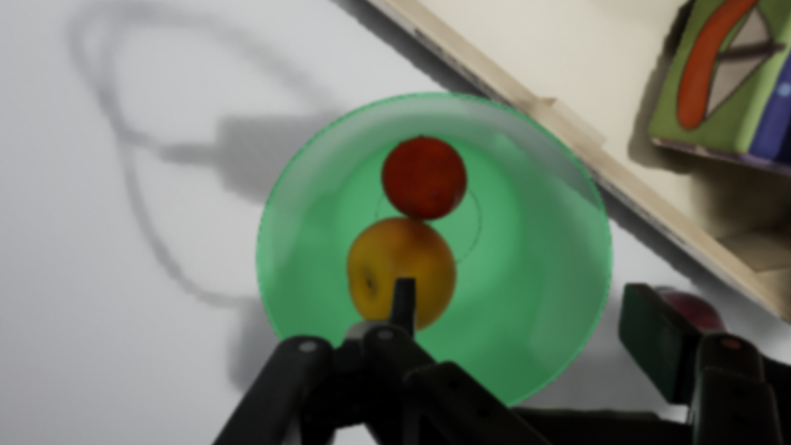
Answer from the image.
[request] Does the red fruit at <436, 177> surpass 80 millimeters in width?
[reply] no
